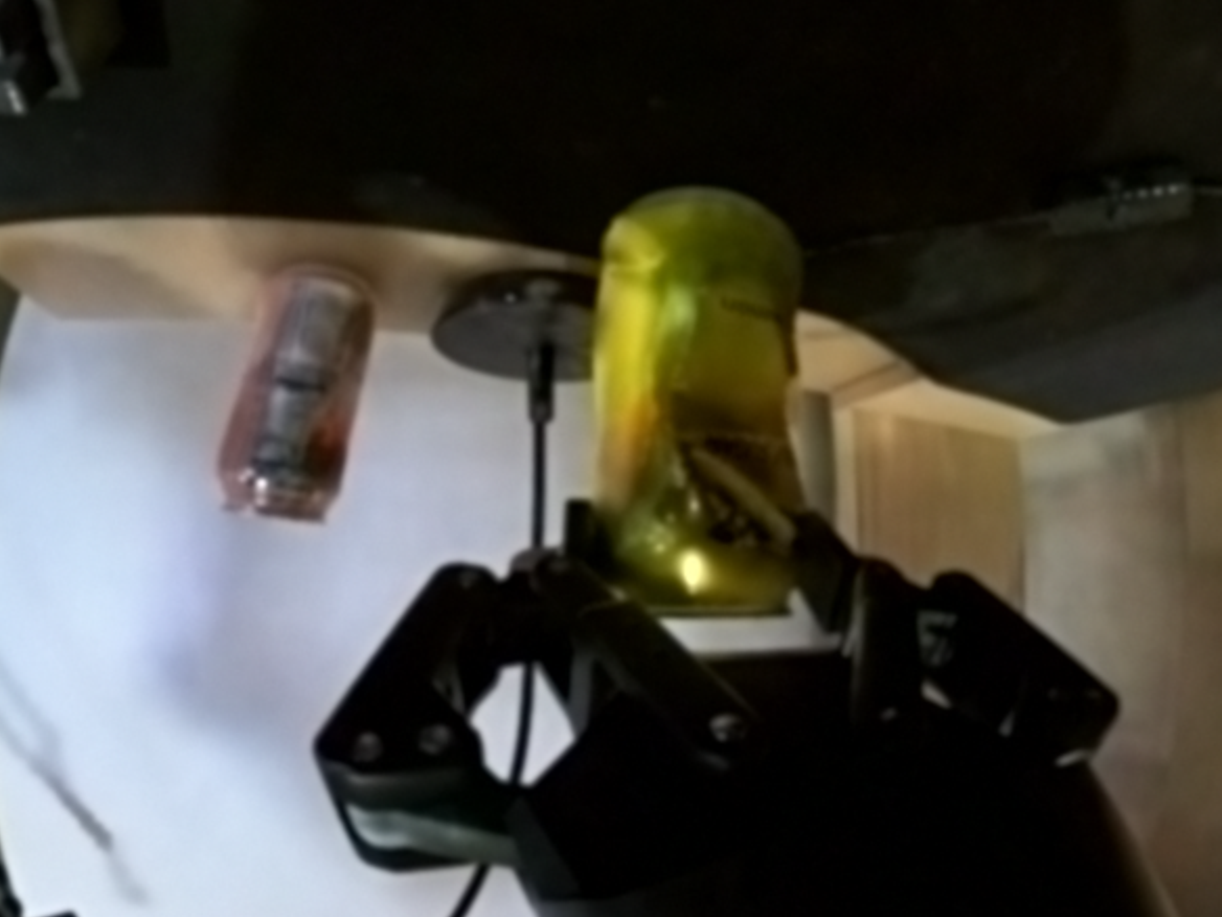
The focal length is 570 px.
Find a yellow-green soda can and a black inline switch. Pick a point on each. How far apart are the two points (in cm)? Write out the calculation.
Yellow-green soda can: pixel (660, 488), depth ≈ 12.8 cm
Black inline switch: pixel (1153, 195), depth ≈ 10.6 cm
Gap in the image plane ≈ 19.1 cm
Depth gap = 12.8 - 10.6 = 2.2 cm
Total distance = √(gap in the image plane² + depth gap²) = √(19.1² + 2.2²) = 19.2 cm
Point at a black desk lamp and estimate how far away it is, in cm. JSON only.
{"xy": [494, 338], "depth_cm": 28.4}
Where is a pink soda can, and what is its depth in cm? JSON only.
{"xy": [310, 304], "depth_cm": 22.4}
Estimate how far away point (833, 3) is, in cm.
9.4
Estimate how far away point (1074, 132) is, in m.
0.11
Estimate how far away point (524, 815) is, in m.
0.06
